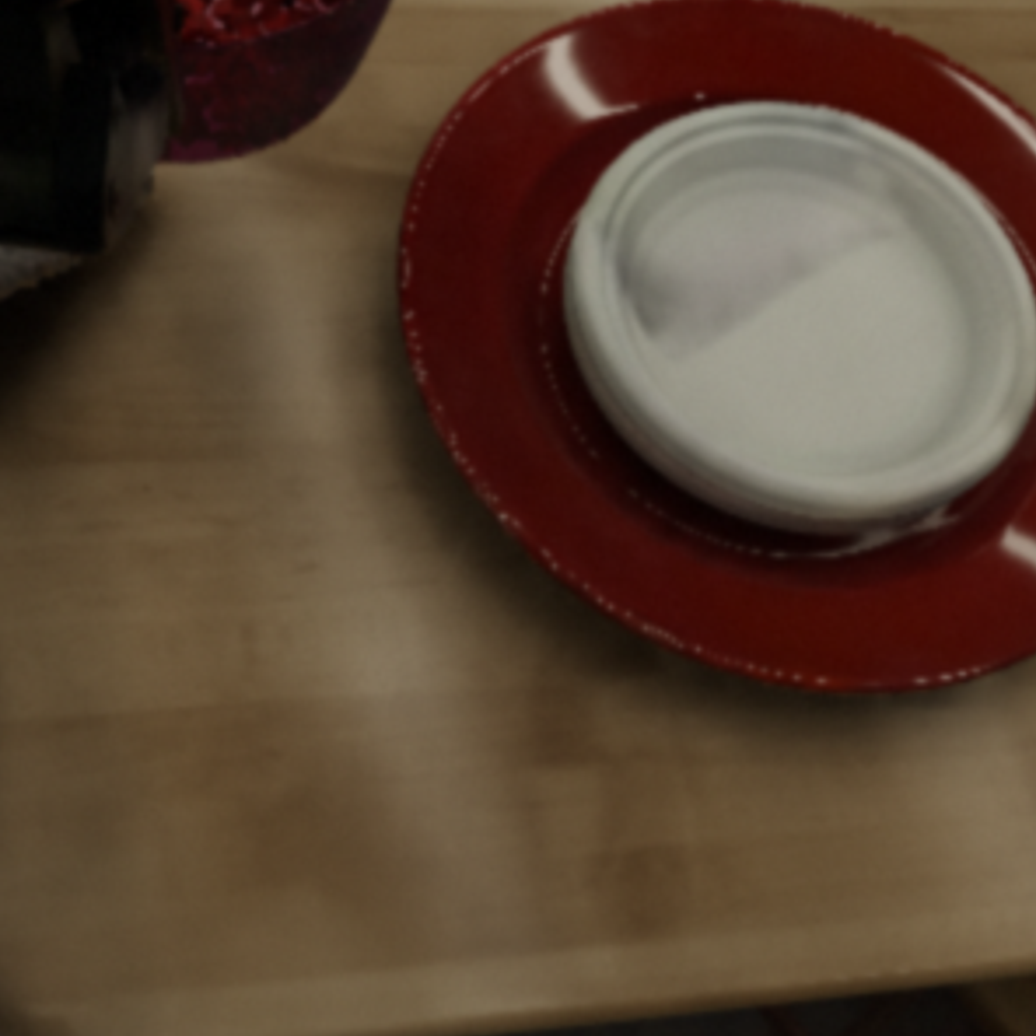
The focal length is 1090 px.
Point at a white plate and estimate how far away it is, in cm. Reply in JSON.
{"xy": [775, 369], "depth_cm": 35.0}
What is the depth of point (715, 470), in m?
0.320
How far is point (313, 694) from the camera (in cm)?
31.9
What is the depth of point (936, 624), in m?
0.324
